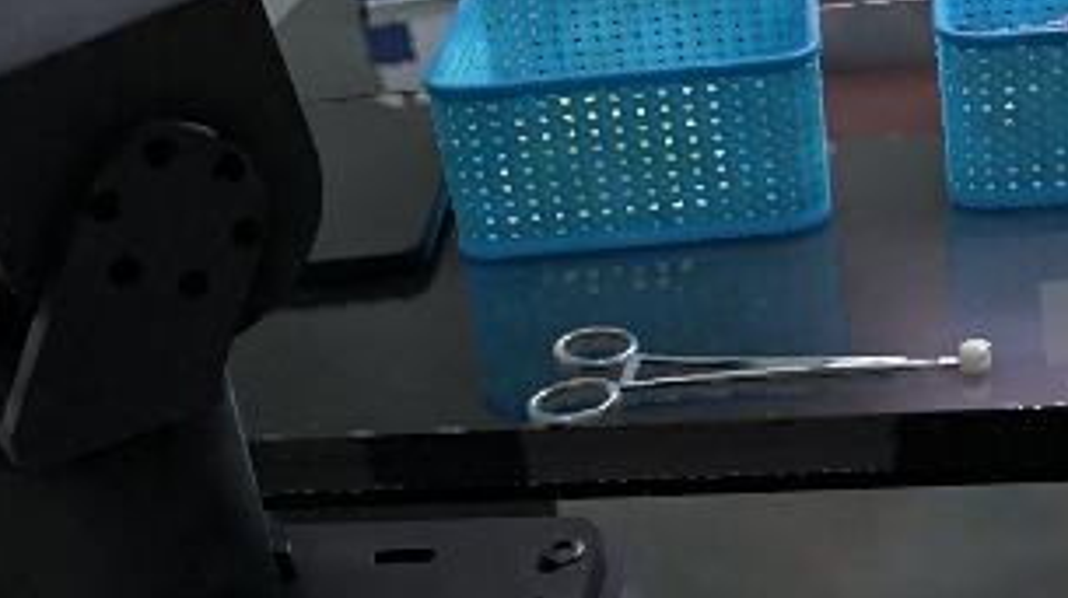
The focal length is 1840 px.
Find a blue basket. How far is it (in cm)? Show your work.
Pixel: (772, 194)
Edges: (434, 118), (822, 83)
Apparent span = √((822 − 434)² + (118 − 83)²) = 390 px
True span ≈ 12.5 cm
Distance from the camera = focal length × true span / apparent span = 1840 × 12.5 / 390 = 59.0 cm
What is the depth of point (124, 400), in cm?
34.7
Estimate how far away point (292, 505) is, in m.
0.576
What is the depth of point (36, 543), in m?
0.363
